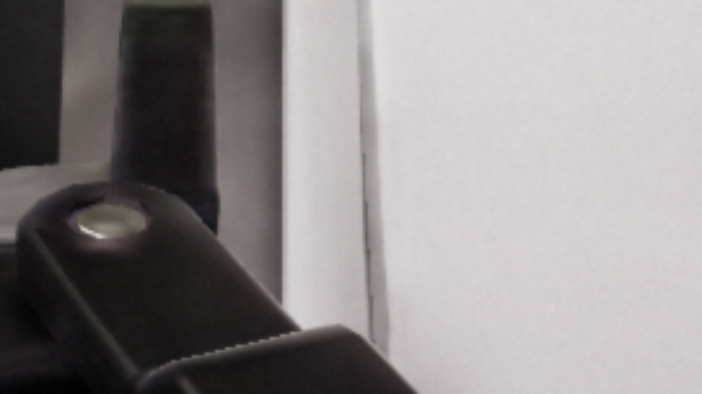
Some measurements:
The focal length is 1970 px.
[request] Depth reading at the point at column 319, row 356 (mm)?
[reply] 102 millimetres
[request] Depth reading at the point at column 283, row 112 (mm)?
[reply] 223 millimetres
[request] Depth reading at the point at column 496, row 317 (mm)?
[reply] 157 millimetres
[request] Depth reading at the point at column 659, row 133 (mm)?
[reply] 162 millimetres
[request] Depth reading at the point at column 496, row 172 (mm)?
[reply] 161 millimetres
